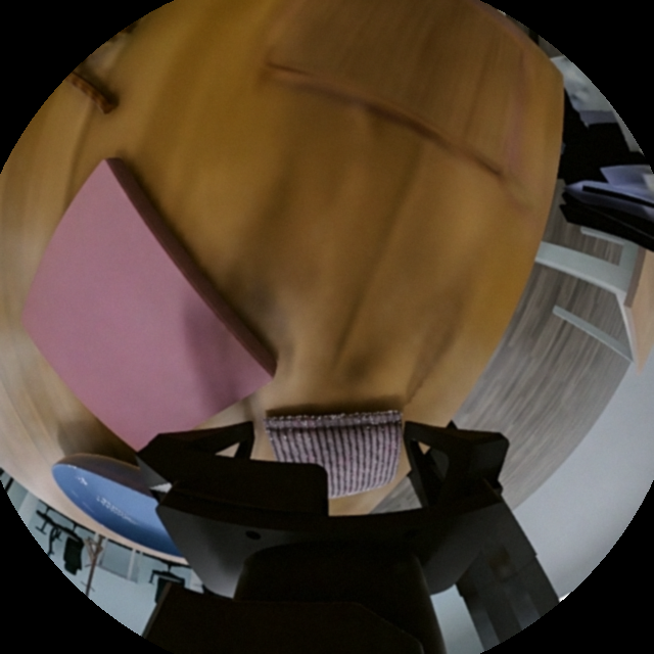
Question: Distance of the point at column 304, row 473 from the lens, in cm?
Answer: 7

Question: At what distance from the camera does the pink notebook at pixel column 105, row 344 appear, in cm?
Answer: 10

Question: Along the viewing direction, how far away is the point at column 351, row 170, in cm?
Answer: 10

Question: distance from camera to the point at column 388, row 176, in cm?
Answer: 10

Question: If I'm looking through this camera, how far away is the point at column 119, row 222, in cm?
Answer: 8

